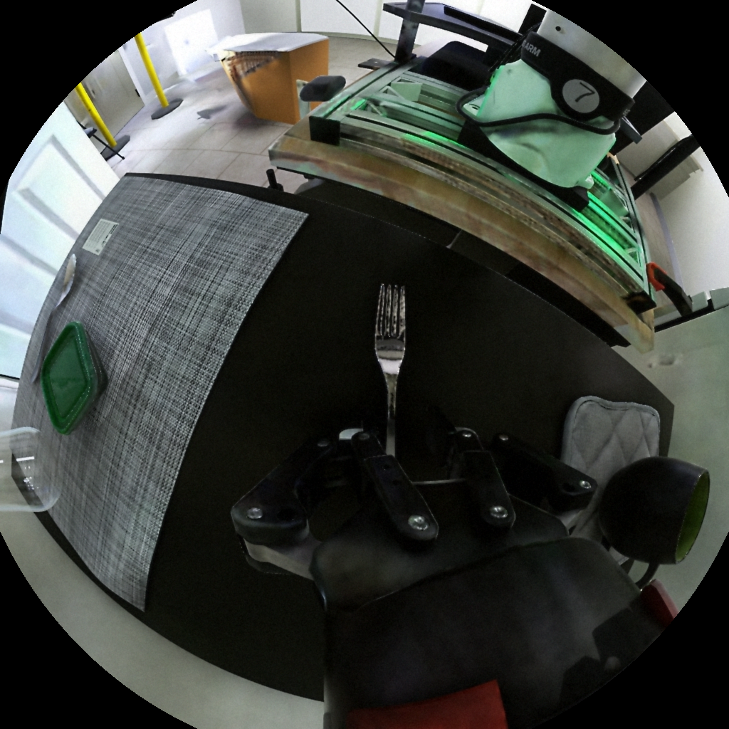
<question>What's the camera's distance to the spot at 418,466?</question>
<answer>It's 7.6 inches away.</answer>
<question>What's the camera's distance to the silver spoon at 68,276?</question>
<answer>It's 7.4 inches away.</answer>
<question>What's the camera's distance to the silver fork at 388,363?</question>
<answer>It's 7.9 inches away.</answer>
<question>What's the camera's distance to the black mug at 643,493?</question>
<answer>It's 5.1 inches away.</answer>
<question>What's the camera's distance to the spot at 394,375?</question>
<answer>It's 7.7 inches away.</answer>
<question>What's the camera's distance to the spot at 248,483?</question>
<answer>It's 7.1 inches away.</answer>
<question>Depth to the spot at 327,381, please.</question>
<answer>Its depth is about 7.8 inches.</answer>
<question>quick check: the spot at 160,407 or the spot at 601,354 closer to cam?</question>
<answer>The spot at 160,407 is nearer.</answer>
